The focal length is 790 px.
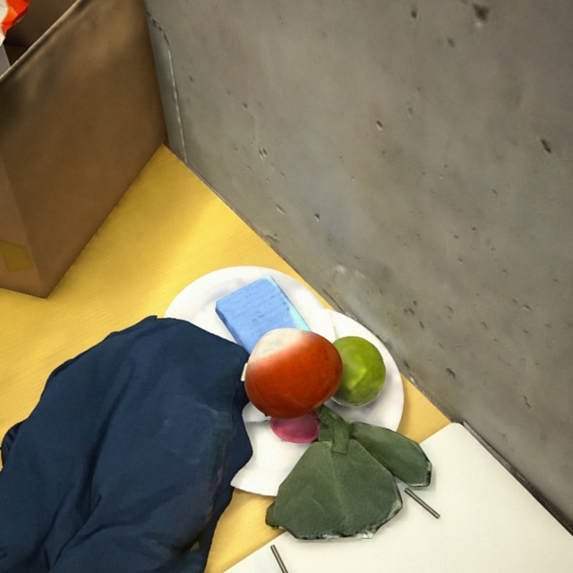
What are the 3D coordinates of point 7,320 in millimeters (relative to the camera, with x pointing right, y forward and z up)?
(-310, 879, -37)

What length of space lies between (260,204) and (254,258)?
0.06m

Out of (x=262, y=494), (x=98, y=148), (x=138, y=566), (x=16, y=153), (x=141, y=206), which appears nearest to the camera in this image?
(x=138, y=566)

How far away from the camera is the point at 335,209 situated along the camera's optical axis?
0.77m

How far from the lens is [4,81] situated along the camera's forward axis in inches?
28.77

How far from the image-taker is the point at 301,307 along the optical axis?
2.763 feet

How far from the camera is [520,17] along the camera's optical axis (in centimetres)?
47.1

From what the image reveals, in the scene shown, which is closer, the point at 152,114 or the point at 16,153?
the point at 16,153

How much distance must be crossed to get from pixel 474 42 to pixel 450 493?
0.40 metres

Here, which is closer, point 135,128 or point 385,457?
point 385,457

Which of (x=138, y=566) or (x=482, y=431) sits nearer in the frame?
(x=138, y=566)

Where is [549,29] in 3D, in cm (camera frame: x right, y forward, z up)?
(15.2, 45.8, 14.9)

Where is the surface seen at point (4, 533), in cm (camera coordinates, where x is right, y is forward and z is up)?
(-23.6, 66.2, -20.7)

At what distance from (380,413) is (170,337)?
21.4cm

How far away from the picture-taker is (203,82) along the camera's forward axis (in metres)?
0.89

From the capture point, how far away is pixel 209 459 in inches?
26.79

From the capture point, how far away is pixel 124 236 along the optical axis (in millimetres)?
964

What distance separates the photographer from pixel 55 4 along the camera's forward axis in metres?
1.05

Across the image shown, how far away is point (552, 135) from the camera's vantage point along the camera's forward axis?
49.3 centimetres

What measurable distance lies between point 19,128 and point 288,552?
1.549ft

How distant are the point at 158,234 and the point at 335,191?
0.959 ft

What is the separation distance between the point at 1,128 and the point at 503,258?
473 millimetres

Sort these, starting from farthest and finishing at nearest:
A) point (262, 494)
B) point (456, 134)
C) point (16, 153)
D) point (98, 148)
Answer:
point (98, 148)
point (16, 153)
point (262, 494)
point (456, 134)
